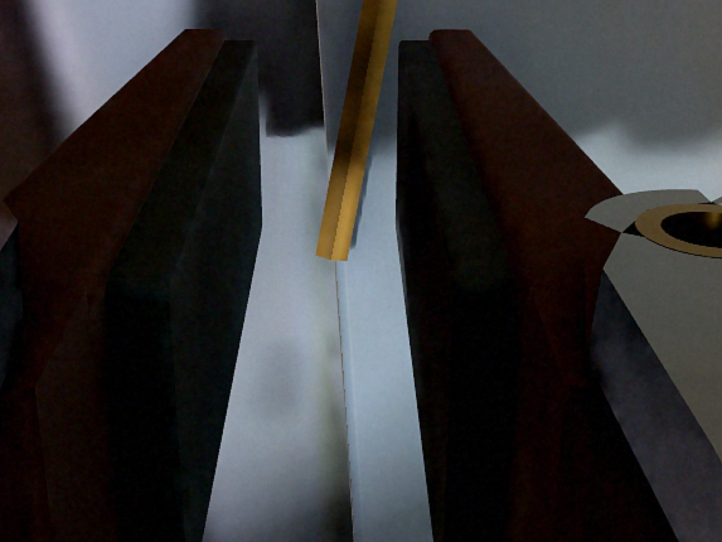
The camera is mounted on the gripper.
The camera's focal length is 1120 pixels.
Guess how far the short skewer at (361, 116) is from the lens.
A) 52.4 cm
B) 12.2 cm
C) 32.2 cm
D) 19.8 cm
B)

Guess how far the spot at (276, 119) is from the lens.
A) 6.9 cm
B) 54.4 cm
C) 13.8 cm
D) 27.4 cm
C)

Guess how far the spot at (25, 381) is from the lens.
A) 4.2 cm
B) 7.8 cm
A)

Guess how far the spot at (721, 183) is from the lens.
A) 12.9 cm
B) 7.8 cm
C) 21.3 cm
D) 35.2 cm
A)

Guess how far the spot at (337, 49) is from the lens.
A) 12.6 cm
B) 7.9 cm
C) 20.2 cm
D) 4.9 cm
A)

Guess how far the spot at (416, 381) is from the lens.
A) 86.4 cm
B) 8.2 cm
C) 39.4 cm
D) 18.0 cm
B)

